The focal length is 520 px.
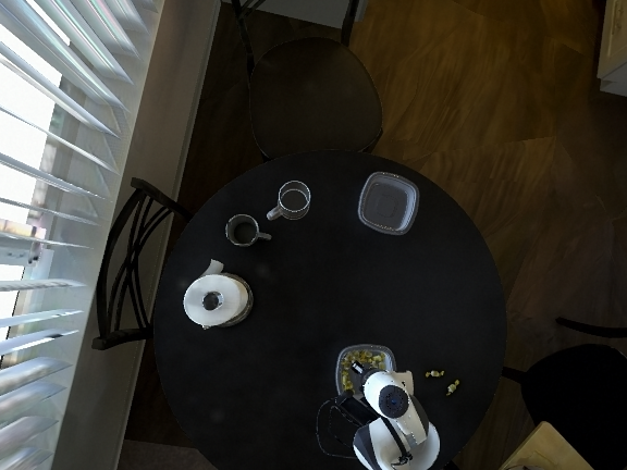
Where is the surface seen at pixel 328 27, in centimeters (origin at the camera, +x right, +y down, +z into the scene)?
(6.9, -96.1, 240.3)

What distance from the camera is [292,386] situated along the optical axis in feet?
4.998

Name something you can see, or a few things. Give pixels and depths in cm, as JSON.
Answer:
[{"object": "dark gray cup", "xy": [238, 224], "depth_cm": 155.0}, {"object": "empty clear plastic container", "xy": [393, 212], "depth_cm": 158.7}, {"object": "clear glass mug", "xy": [293, 207], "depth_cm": 155.5}, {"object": "chair", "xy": [297, 114], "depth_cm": 188.5}]

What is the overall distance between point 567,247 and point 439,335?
3.904ft

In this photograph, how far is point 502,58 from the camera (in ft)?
8.031

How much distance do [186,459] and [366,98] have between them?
163.2 cm

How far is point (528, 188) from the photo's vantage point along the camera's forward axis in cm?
239.6

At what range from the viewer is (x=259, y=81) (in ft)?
6.219

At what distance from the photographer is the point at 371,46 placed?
240.9 cm

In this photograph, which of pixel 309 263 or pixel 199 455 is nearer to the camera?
pixel 309 263

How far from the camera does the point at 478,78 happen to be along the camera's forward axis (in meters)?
2.430

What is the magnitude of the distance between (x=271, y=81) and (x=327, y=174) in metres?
0.521

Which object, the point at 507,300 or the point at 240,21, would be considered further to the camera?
the point at 507,300

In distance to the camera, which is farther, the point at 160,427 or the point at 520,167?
the point at 520,167

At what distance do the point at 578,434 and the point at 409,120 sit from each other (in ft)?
4.859

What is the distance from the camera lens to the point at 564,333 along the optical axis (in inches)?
92.27

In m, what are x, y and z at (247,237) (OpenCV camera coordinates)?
(-0.193, 0.008, 1.550)

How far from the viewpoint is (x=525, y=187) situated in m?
2.396
